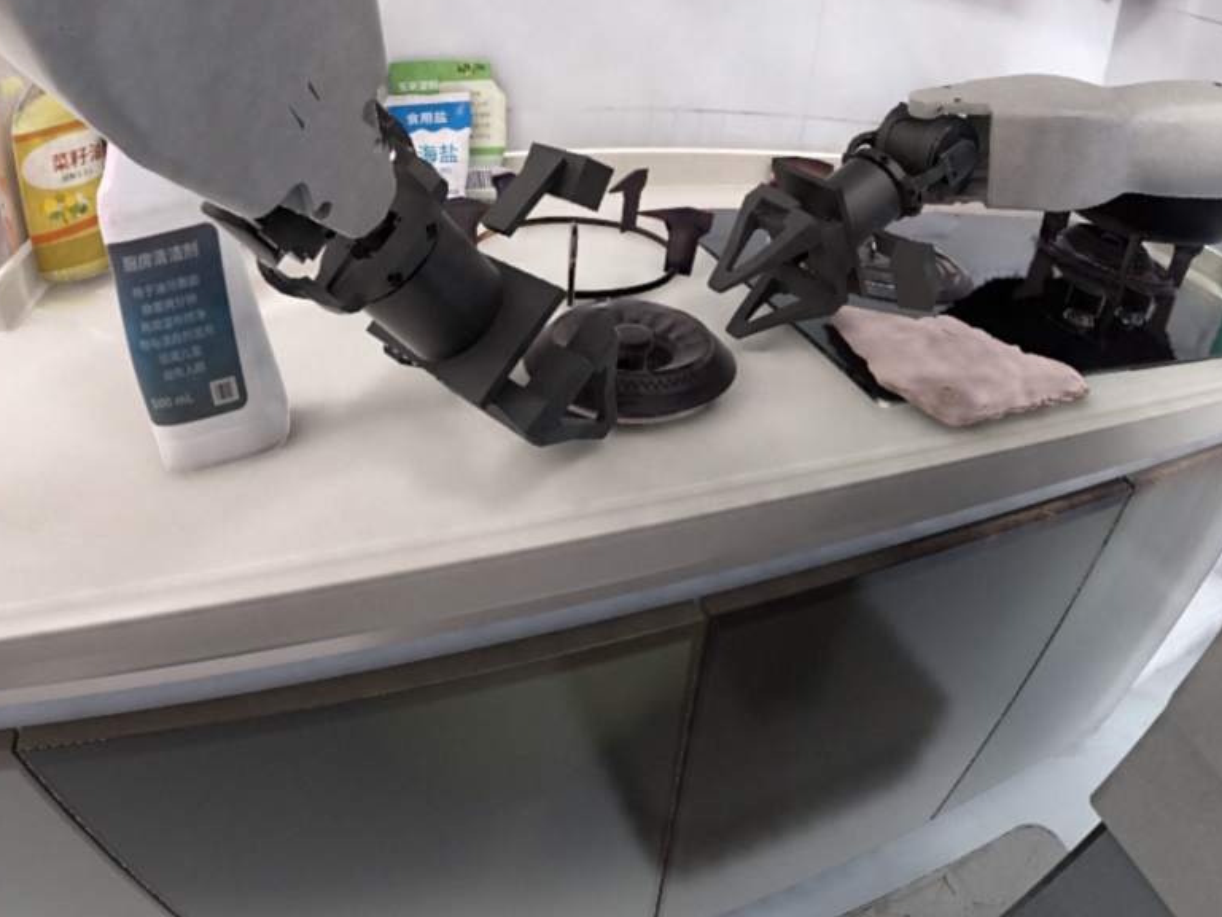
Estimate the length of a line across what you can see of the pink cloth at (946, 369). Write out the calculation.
Real size ≈ 17.1 cm
Edges: (830, 321), (1038, 407)
Size in the image = √((1038 − 830)² + (407 − 321)²) = 225 px
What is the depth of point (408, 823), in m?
0.474
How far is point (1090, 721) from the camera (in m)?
1.172
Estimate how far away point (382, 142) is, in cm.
22.7
